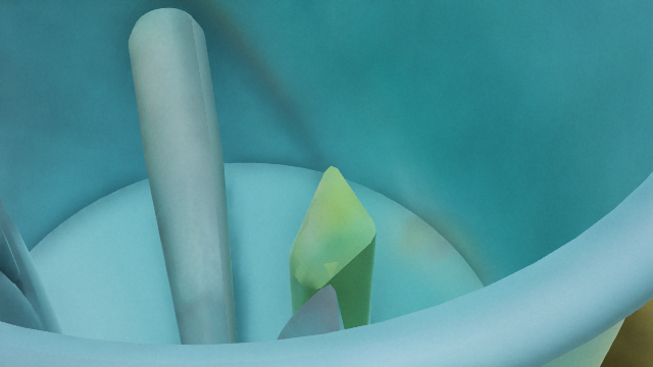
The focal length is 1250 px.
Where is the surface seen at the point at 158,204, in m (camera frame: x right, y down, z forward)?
(-0.043, 0.005, 0.322)

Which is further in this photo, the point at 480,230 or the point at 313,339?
the point at 480,230

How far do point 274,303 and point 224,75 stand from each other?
72 millimetres

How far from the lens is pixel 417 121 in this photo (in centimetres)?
37.7

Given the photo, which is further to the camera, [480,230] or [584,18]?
[480,230]

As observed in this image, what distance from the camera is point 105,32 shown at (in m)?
0.364

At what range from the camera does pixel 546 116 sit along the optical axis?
331mm

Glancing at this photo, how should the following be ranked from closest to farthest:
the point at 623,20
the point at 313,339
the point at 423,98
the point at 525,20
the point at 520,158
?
the point at 313,339
the point at 623,20
the point at 525,20
the point at 520,158
the point at 423,98

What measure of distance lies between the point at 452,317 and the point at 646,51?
12.9 centimetres

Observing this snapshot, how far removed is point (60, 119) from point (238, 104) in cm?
5.6

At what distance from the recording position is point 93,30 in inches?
14.24

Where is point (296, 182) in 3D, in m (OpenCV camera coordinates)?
(-0.010, 0.000, 0.405)

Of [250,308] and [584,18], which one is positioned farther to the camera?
[250,308]

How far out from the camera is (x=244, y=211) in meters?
0.397

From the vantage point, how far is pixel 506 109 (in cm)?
34.6

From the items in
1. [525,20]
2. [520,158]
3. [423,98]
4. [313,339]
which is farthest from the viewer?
[423,98]

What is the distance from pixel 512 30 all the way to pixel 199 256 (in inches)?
4.03

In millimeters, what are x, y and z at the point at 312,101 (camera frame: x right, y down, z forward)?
(-4, -26, 391)

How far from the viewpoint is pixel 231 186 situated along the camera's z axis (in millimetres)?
403

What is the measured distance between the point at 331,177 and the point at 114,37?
0.265ft

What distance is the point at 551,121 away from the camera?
1.079 ft

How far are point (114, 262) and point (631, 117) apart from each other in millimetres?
171

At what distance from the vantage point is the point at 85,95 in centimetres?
37.4
